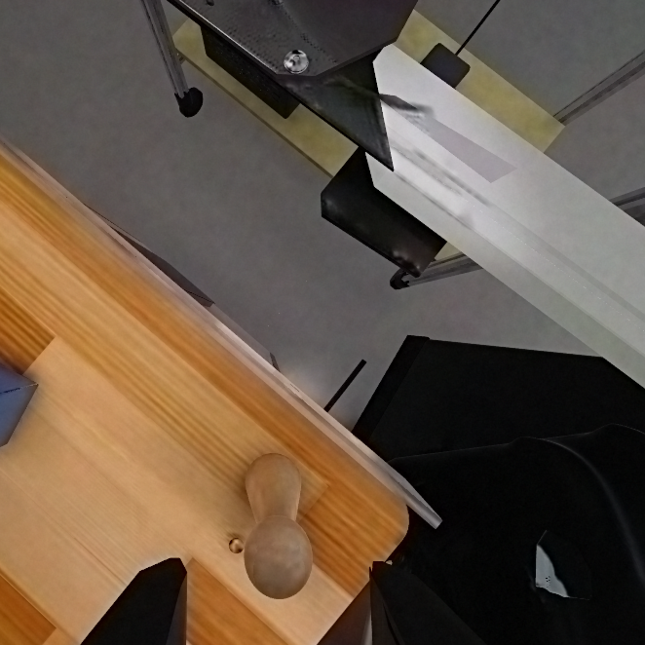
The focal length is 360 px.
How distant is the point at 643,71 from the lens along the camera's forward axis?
49.2 centimetres

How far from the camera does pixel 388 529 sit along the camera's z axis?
0.170 m

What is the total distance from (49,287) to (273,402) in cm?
11.3

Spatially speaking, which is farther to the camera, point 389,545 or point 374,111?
point 389,545

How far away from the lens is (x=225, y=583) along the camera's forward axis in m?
0.157

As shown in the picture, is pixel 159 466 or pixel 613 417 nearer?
pixel 159 466

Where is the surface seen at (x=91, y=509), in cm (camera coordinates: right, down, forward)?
(-10.4, 8.1, 14.6)

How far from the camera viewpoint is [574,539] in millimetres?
243

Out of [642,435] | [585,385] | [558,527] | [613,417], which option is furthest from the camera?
[585,385]

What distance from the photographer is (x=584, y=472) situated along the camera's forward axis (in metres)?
0.243

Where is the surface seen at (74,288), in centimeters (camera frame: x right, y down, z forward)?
(-11.4, -1.5, 14.3)

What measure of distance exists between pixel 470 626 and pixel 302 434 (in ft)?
0.635

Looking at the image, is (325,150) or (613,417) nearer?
(613,417)

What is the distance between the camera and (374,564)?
0.099m

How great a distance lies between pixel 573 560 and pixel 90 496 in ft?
0.792

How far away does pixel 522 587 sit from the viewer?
0.252 meters

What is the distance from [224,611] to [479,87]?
0.688 metres

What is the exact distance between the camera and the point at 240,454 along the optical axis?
0.518ft

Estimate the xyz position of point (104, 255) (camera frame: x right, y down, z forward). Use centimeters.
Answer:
(-10.1, -3.1, 14.6)

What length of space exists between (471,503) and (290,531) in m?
0.256

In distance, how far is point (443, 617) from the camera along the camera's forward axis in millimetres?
83

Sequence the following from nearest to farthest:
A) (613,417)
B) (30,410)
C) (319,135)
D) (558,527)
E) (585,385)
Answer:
(30,410), (558,527), (613,417), (585,385), (319,135)

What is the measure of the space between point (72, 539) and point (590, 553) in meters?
0.260
